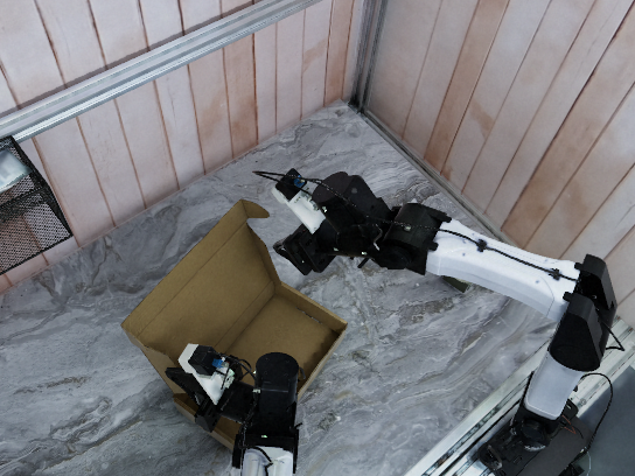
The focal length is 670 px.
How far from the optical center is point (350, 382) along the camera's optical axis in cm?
118.8

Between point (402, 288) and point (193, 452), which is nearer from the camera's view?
point (193, 452)

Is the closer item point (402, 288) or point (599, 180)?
point (599, 180)

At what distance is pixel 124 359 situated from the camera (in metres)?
1.180

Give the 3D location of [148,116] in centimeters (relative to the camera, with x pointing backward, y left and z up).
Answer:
(-118.3, 29.5, 21.4)

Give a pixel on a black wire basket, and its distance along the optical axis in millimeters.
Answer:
[43, 191], 906 millimeters

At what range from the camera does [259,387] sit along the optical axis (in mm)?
896

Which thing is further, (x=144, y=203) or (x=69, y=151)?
(x=144, y=203)

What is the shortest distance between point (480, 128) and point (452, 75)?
0.397 ft

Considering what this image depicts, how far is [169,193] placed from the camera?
136.9 centimetres

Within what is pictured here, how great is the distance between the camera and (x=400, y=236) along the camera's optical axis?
2.774 ft

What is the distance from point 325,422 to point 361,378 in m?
0.103

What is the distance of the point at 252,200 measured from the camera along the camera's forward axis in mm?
1374

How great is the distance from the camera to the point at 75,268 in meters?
1.264

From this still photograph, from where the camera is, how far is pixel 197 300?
42.37 inches

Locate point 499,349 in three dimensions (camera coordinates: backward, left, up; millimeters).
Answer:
(-1244, -339, -208)

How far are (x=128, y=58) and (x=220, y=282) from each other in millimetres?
383

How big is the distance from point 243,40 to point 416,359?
0.656m
